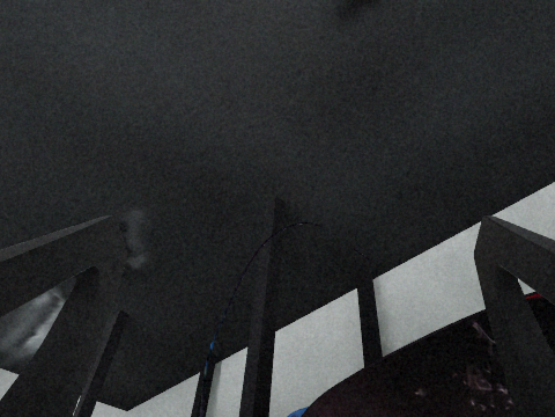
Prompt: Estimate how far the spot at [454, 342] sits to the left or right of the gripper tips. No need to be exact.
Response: right: 5in

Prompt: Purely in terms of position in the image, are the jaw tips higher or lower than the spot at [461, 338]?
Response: higher

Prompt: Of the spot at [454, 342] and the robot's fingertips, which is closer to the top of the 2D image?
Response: the robot's fingertips

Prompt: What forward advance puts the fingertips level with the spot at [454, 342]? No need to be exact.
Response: approximately 7in

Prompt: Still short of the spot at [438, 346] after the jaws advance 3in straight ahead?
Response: yes

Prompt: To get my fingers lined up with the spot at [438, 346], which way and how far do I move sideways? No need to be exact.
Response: right: 5in

